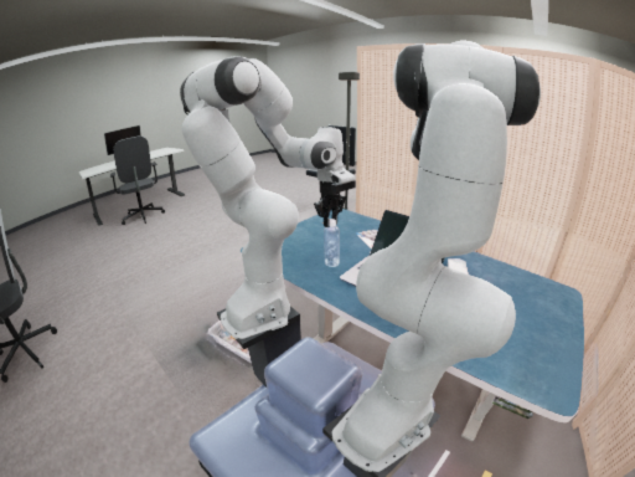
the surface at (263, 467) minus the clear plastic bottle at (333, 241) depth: -0.35 m
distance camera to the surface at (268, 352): 0.86 m
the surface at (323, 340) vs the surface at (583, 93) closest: the surface at (583, 93)
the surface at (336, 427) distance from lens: 0.53 m
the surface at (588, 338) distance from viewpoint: 1.20 m
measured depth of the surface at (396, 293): 0.39 m
